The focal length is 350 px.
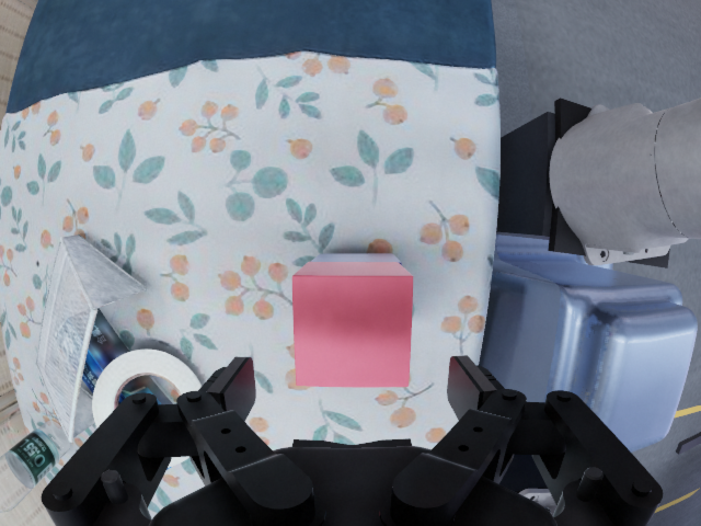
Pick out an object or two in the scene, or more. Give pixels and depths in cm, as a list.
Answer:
- pinkish-red cube [358,336]: 20.1 cm
- white mesh rack [75,312]: 27.1 cm

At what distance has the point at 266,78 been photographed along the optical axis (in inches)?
12.45

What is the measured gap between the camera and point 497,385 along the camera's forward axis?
0.117 m

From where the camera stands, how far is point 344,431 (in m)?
0.359

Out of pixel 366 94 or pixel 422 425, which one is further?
pixel 422 425

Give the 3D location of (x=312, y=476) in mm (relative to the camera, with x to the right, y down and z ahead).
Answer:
(-8, 48, 68)

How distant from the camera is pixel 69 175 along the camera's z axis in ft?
1.079

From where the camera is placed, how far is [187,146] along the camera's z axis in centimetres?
32.5

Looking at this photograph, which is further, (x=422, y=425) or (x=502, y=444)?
(x=422, y=425)

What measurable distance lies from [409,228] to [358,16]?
9.28 inches

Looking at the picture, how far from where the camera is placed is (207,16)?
30.7 cm

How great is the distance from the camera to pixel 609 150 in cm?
23.3

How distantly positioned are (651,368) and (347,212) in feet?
1.428

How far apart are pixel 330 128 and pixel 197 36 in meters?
0.199

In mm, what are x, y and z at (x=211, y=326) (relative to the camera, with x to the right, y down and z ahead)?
(-148, 67, 347)

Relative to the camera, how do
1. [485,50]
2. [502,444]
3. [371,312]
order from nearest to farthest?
[502,444] < [371,312] < [485,50]

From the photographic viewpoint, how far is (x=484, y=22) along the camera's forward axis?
1.000 ft

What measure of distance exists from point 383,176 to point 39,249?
46.0 cm
